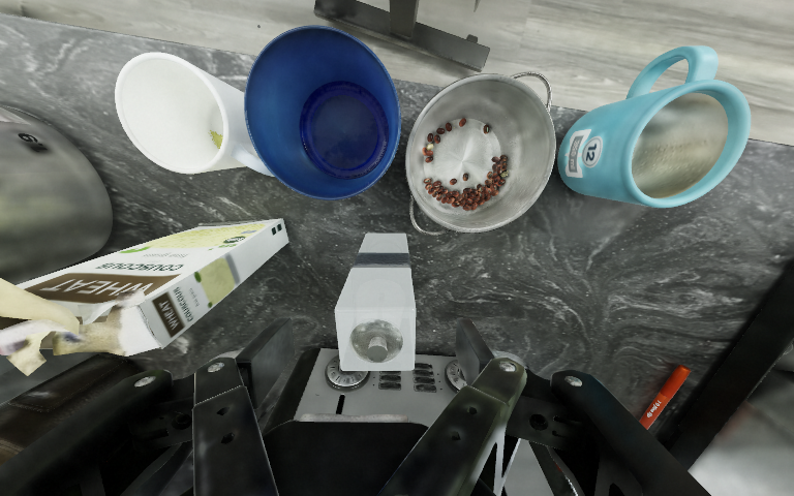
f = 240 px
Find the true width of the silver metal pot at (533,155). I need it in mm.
roughly 120 millimetres
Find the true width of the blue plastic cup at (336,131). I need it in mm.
roughly 84 millimetres
